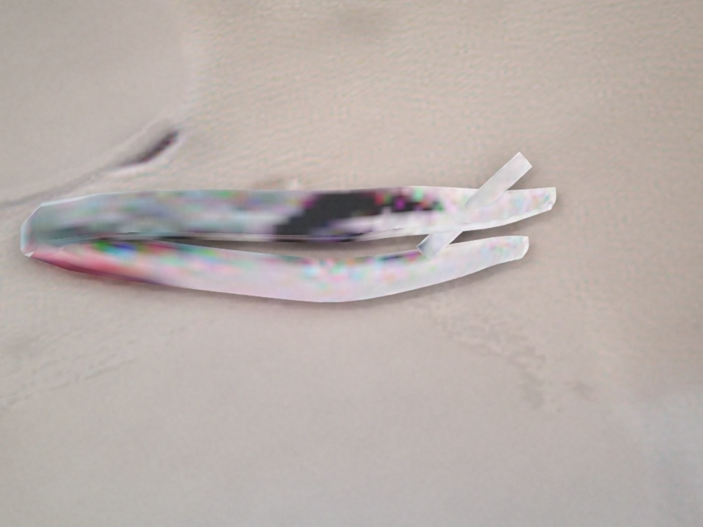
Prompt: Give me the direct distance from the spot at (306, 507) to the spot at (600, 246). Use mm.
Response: 84 millimeters

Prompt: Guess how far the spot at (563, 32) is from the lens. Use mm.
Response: 595 millimeters

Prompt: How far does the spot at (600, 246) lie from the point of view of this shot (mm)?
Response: 535 millimeters

